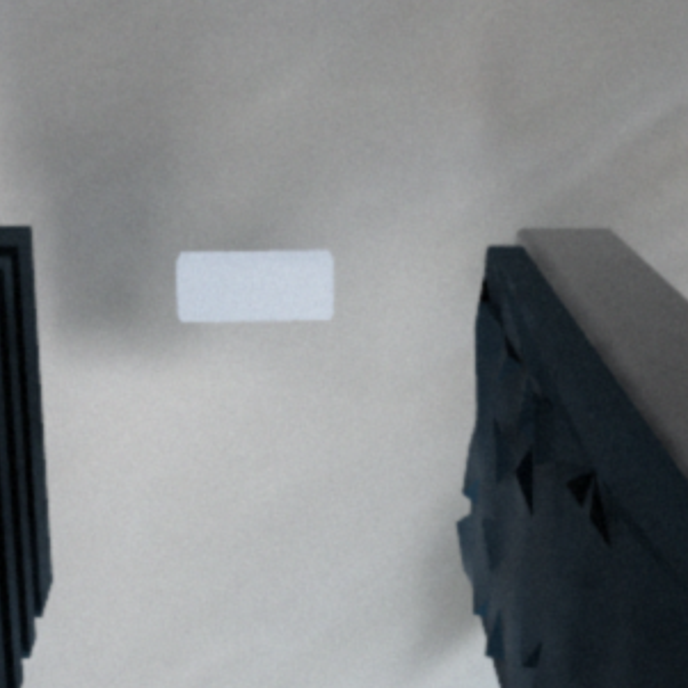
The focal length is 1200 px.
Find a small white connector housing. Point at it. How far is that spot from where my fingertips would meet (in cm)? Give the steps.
Where the fingertips would meet: pixel (249, 412), depth ≈ 7.4 cm
Small white connector housing: pixel (213, 277), depth ≈ 9.1 cm
Forward = object depth − fingertip depth = 9.1 − 7.4 = 1.7 cm
Right of the fingertips ≈ -0.3 cm
Down from the fingertips ≈ -0.8 cm
Total distance = √(forward² + right² + down²) = √(1.7² + (-0.3)² + (-0.8)²) = 1.9 cm
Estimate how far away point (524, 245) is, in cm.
7.0
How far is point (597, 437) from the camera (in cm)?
4.8
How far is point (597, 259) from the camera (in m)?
0.07
